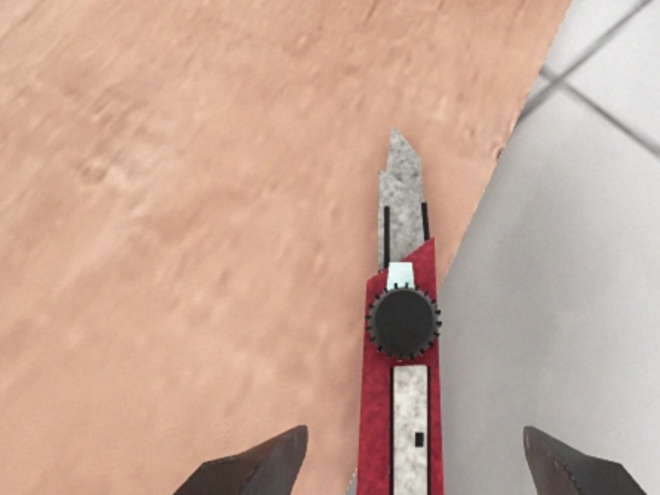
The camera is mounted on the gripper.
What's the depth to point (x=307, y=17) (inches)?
around 9 inches
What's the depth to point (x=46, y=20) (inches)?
around 10 inches
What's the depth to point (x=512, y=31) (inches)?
around 8 inches
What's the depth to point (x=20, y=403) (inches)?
around 7 inches
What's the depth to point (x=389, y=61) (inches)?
around 8 inches
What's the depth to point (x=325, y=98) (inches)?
around 8 inches
